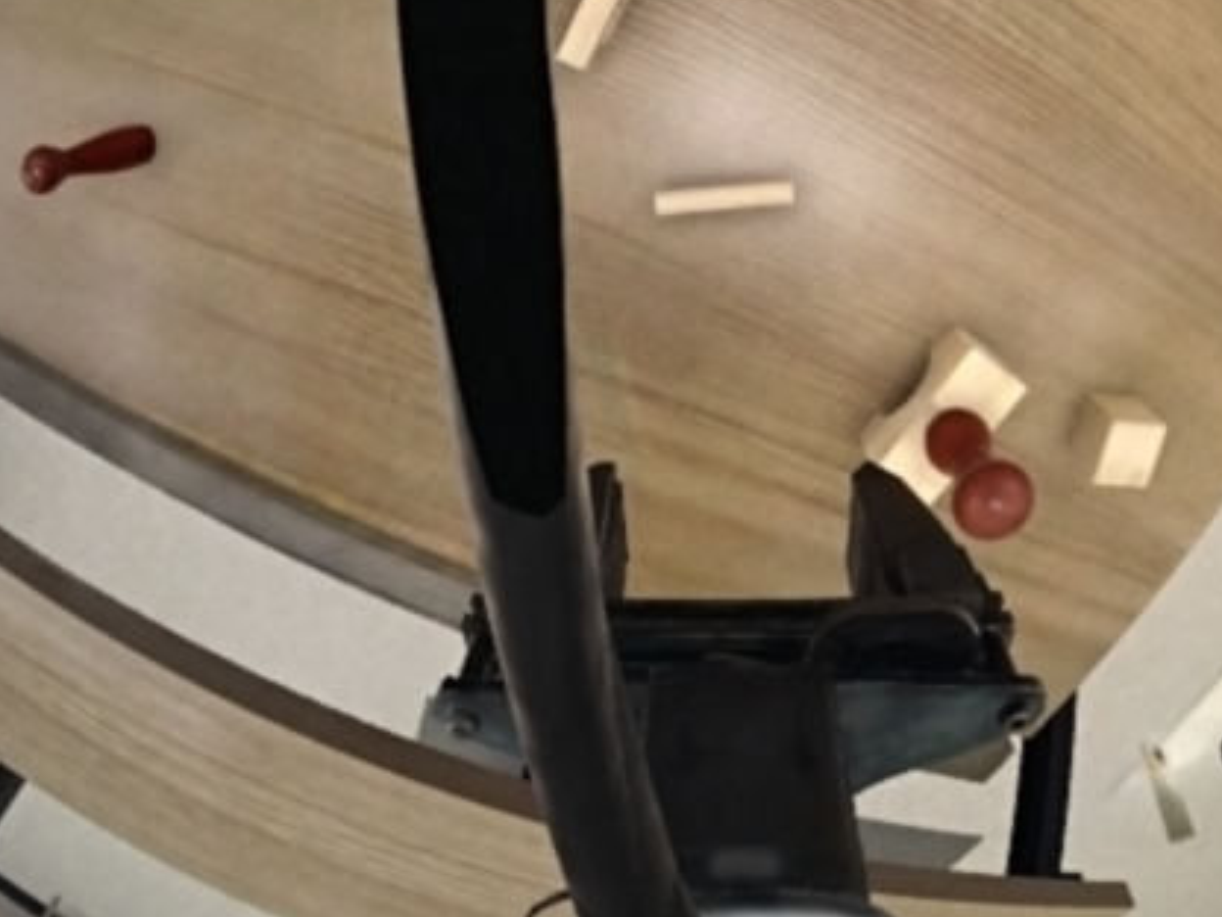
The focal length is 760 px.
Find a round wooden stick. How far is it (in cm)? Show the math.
Location: (724, 195)
Endpoints: (655, 203), (792, 191)
Size in pixels = √((792 - 655)² + (203 - 191)²) = 138 px
Actual size ≈ 4.8 cm
Depth = focal length × actual size / size in pixels = 760 × 4.8 / 138 = 26.4 cm
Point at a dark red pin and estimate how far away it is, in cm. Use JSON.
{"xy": [39, 180], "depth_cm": 18.6}
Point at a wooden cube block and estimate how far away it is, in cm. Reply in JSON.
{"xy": [1108, 448], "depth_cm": 27.7}
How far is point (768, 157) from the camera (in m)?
0.261
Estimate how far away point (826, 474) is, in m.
0.314
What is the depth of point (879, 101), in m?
0.252
